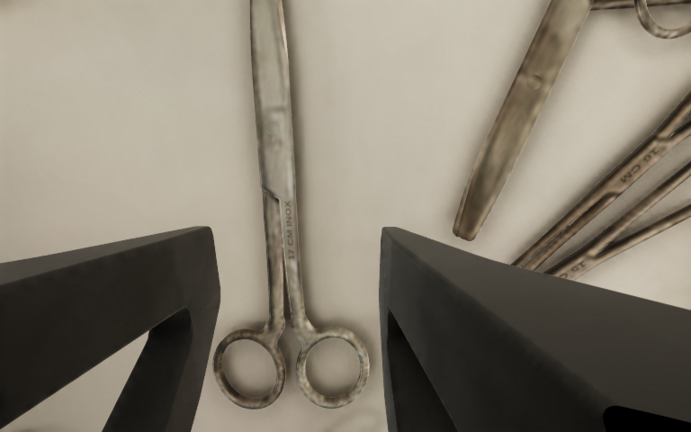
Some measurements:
estimated depth of the steel scissors at (277, 109): 0.148 m.
sensor-to-point (157, 204) distance: 0.161 m.
distance camera to the long steel forceps at (598, 253): 0.151 m.
range the long steel forceps at (598, 253) to the steel scissors at (277, 109): 0.113 m.
closer one (point (502, 176), point (386, 380)): Point (386, 380).
depth reading for point (354, 227): 0.158 m.
